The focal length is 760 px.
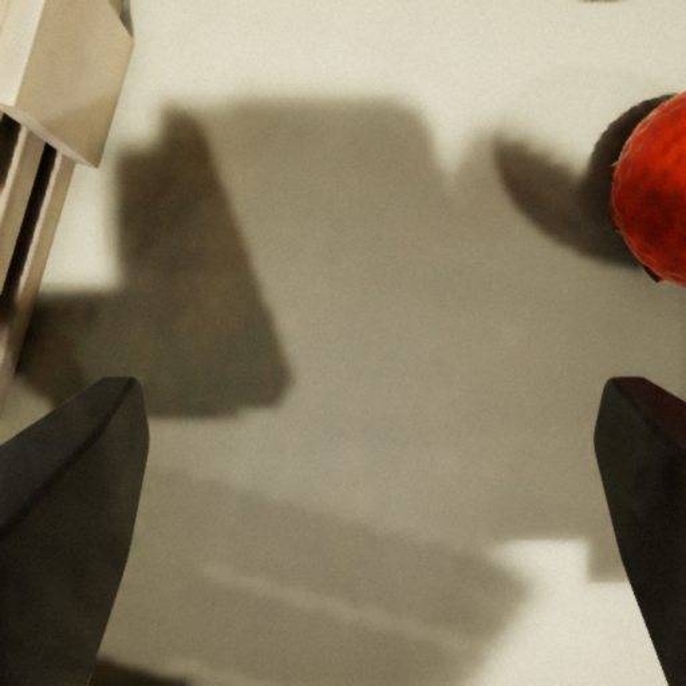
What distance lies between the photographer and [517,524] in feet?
0.590

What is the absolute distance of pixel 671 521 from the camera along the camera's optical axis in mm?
74

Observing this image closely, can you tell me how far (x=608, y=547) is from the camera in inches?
7.11

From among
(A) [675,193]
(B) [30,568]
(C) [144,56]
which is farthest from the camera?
(C) [144,56]

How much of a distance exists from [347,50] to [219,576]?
0.126 meters

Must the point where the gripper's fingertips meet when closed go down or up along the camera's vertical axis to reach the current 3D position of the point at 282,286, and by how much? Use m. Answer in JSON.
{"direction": "up", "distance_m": 0.022}

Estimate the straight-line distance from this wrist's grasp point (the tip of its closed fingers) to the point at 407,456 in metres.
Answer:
0.088

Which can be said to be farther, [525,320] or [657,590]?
[525,320]

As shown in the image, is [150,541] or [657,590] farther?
[150,541]

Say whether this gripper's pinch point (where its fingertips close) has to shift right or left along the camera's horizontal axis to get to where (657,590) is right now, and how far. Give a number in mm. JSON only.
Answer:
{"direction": "right", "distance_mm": 28}

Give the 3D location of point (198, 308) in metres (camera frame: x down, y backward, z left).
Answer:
(-0.008, -0.176, 0.033)

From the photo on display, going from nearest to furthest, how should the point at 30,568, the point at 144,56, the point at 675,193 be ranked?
the point at 30,568, the point at 675,193, the point at 144,56

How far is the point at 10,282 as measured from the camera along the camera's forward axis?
0.542ft

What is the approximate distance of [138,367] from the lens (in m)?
0.176

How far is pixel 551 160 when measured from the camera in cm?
17.9

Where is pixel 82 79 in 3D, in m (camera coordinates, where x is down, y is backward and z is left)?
(-0.052, -0.151, 0.052)

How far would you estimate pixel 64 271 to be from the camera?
0.175 metres

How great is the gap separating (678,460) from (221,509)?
0.408ft

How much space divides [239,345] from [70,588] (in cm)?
10.8

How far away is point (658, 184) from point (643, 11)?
5.9cm

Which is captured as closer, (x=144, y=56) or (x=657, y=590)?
(x=657, y=590)

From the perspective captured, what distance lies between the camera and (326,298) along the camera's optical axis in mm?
177

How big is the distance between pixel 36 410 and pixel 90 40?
0.082 m

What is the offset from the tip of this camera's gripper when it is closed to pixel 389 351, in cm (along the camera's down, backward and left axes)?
(-0.7, -8.5, -0.7)

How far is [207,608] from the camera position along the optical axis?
17.8 cm

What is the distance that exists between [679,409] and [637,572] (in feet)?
0.059

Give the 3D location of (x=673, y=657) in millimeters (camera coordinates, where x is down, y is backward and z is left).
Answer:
(31, -75, -33)
